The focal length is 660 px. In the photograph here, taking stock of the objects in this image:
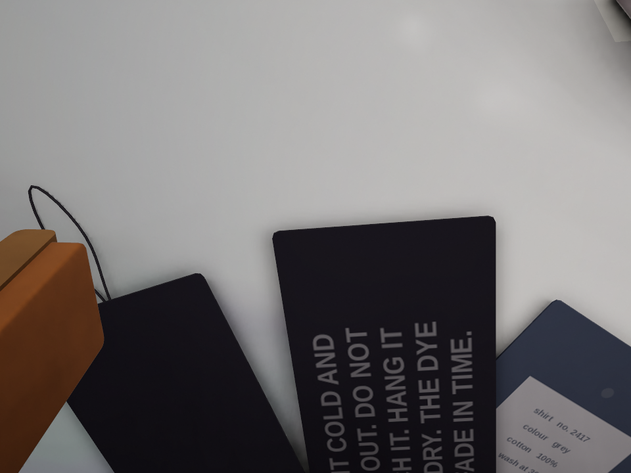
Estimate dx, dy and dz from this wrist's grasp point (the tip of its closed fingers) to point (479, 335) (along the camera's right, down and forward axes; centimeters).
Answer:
(2.9, 1.6, 8.4)

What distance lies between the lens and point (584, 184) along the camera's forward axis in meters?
0.137

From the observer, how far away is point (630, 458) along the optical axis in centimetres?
16.7

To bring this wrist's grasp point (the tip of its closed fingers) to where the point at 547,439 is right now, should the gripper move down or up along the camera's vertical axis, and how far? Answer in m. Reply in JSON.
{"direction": "down", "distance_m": 0.046}

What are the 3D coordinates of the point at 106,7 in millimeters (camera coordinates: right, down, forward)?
(-39, -43, 126)

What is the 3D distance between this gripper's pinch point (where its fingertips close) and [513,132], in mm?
80

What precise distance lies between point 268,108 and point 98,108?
3.4 cm

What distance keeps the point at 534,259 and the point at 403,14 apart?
0.203 ft

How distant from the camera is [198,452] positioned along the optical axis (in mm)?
170

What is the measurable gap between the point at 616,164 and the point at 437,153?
38mm

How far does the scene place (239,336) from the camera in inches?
6.24

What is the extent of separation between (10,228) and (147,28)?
0.182ft

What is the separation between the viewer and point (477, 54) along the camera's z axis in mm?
126

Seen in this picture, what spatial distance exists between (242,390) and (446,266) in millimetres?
58

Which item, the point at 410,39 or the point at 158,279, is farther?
the point at 158,279

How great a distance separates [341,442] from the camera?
0.166 metres

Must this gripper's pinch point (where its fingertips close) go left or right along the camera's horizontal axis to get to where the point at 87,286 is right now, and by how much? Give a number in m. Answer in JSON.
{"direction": "left", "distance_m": 0.031}

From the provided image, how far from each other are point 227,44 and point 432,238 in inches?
2.26

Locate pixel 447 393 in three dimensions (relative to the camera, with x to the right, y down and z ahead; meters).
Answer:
(0.032, 0.038, 0.157)

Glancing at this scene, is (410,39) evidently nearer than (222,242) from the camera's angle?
Yes

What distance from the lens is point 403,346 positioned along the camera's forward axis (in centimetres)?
15.2

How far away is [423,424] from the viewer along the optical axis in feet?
0.530

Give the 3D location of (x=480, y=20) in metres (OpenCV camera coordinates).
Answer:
(0.031, -0.041, 0.123)

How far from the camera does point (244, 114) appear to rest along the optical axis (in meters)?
0.134
